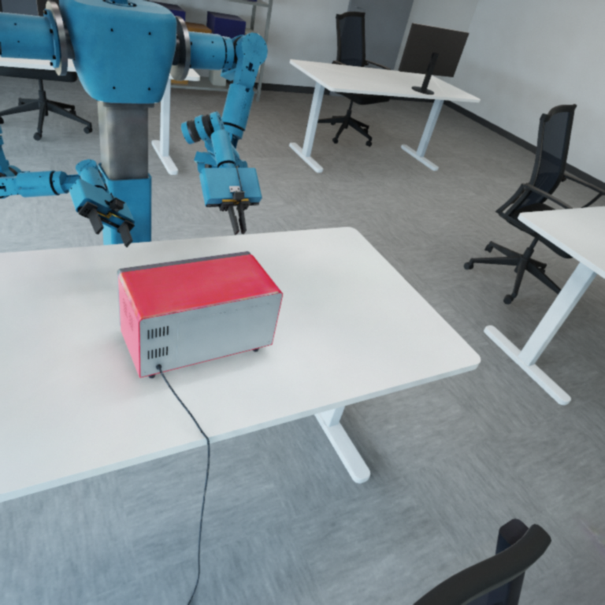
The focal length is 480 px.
Judge whether the toaster oven at (227, 300) lies more than 0.6 metres away from the camera. -> yes
i need the depth for the spot at pixel (460, 445)
I need it in metres. Tell me briefly. -> The camera is separated from the spot at pixel (460, 445) by 2.05 metres.
What's the depth to the spot at pixel (576, 561) (metres)? Tell me briefly. -> The spot at pixel (576, 561) appears at a camera distance of 1.74 metres.
